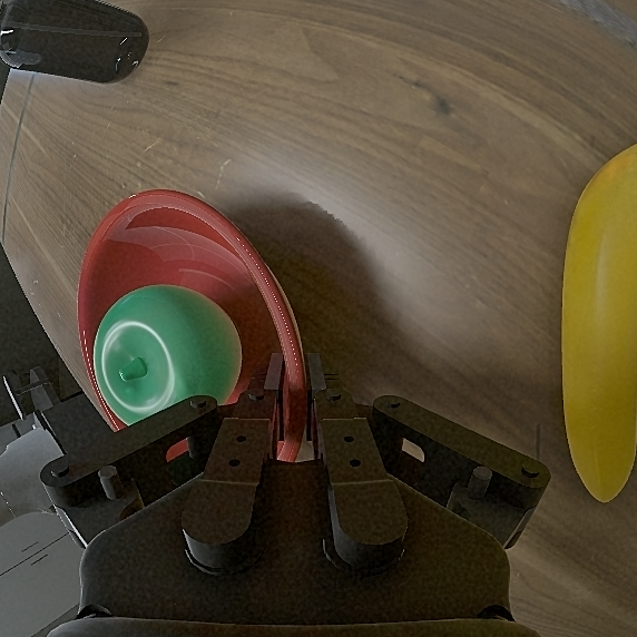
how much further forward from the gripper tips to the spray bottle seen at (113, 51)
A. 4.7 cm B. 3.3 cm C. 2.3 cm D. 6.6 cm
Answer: D
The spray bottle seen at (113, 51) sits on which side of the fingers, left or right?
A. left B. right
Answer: A
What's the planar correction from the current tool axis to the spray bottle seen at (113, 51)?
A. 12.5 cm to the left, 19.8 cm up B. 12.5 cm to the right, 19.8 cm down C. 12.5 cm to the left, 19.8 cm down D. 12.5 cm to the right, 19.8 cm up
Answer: A
